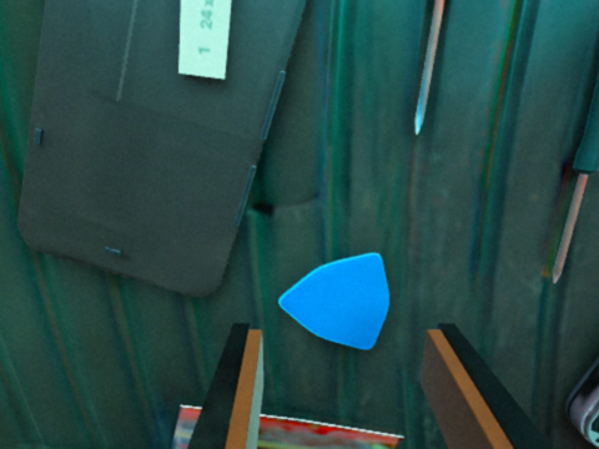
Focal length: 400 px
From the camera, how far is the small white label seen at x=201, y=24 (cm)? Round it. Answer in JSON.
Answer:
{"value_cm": 9}
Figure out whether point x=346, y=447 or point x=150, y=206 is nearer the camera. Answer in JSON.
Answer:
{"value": "point x=150, y=206"}
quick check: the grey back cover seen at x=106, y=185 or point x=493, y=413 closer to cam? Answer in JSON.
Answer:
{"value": "point x=493, y=413"}
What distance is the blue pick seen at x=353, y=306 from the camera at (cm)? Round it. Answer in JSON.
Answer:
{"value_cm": 12}
